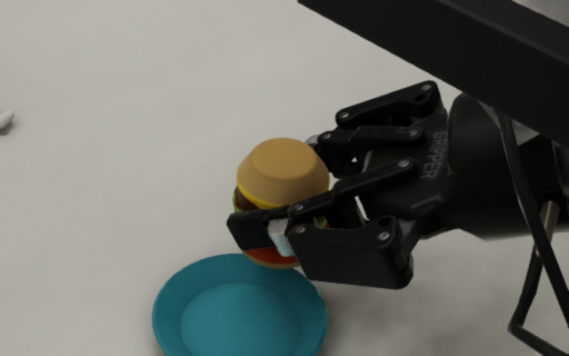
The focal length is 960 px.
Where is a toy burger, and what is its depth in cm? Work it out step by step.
Pixel: (282, 171)
Edge pixels: (236, 181), (324, 162)
Size in pixels = sqrt((324 - 236)^2 + (181 - 162)^2) = 90 px
Actual size ≈ 4.7 cm
Distance from the camera = focal length * actual size / size in pixels = 960 * 4.7 / 90 = 50.1 cm
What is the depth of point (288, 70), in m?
0.74
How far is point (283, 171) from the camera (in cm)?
49.0
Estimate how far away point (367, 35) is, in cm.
26.2
